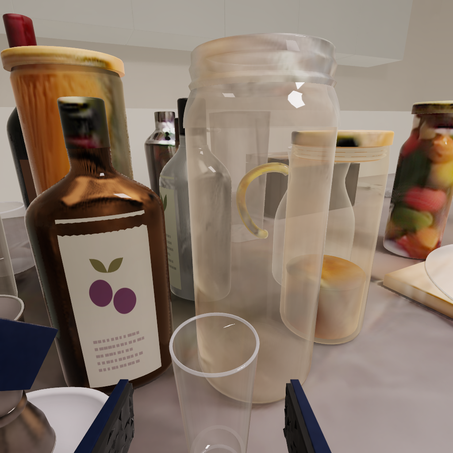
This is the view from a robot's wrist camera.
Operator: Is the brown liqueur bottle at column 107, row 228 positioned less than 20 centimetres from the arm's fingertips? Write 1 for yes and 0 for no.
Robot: 1
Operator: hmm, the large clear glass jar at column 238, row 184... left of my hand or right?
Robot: I'm going with right.
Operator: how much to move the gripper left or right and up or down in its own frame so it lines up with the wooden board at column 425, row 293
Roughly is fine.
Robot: Move the gripper 25 centimetres right and 3 centimetres down.
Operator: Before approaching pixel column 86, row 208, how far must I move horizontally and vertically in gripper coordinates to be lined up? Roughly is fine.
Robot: To line the gripper up with pixel column 86, row 208 in its own frame, it should move 8 centimetres left and 8 centimetres up.
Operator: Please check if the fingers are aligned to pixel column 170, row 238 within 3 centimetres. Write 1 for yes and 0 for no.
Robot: 0
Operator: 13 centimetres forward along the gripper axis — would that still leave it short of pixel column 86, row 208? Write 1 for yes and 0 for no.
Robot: 0
